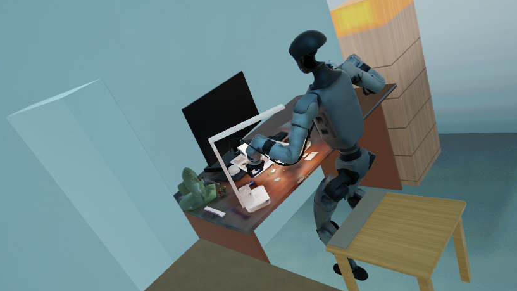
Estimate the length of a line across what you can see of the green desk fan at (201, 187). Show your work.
Physical span ≈ 18.8 cm
Endpoints: (178, 189), (215, 186)
Span in the image = sqrt((215 - 178)^2 + (189 - 186)^2) = 37 px
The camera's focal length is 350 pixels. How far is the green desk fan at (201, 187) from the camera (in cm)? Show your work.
Depth = focal length * physical span / span in the image = 350 * 18.8 / 37 = 177.8 cm
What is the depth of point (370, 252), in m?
1.371
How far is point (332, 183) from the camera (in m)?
1.479
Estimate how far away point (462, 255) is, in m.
1.508
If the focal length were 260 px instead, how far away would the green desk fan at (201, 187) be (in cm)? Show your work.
Depth = focal length * physical span / span in the image = 260 * 18.8 / 37 = 132.1 cm
